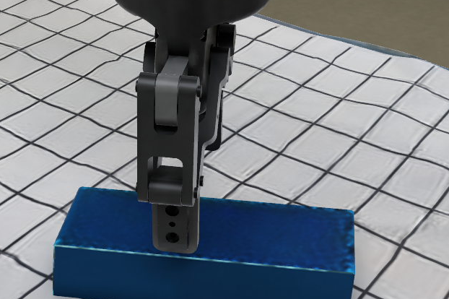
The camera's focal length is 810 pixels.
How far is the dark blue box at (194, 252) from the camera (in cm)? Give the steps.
Actual size: about 15.7 cm
Endpoints: (55, 240), (355, 267)
Size in the image = sqrt((355 - 55)^2 + (267 - 240)^2) = 301 px
Depth = focal length * actual size / size in the image = 810 * 15.7 / 301 = 42.2 cm
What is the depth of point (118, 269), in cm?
42.6
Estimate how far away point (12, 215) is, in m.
0.501
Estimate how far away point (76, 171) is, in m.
0.541
